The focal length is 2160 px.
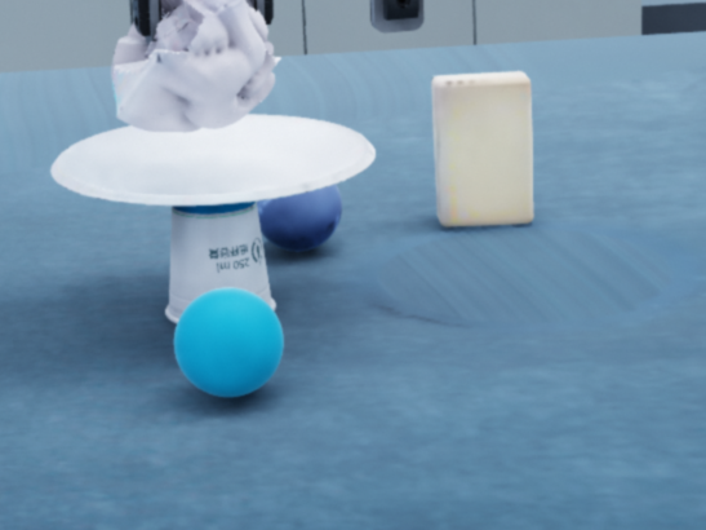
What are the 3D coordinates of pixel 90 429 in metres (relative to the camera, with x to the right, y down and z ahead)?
(-0.147, 0.093, 1.212)

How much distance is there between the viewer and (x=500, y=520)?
1079 millimetres

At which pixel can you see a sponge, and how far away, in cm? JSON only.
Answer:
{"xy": [485, 105], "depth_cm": 152.8}

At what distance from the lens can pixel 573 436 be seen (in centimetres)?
117.9

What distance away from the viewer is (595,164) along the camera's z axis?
170.2cm

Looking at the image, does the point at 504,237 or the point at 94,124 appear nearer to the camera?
the point at 504,237

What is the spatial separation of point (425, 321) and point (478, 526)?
30.8cm

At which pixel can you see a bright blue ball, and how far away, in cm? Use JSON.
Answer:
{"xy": [248, 347], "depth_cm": 121.9}

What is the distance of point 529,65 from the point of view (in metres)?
2.047

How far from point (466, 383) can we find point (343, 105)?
0.700 m

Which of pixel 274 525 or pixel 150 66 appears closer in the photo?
pixel 274 525

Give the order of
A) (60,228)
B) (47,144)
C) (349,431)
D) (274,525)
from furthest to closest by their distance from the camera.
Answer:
(47,144), (60,228), (349,431), (274,525)

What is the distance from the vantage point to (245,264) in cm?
136.4

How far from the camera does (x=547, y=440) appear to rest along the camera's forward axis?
1.175 meters

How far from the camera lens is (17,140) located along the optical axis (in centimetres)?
184.9

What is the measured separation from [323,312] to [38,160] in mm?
473

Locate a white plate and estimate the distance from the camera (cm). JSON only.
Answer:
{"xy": [118, 155], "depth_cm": 140.8}

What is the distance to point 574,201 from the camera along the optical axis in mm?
1609

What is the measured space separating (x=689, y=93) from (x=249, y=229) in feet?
2.201

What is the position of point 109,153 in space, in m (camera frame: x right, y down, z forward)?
(-0.160, -0.073, 1.407)
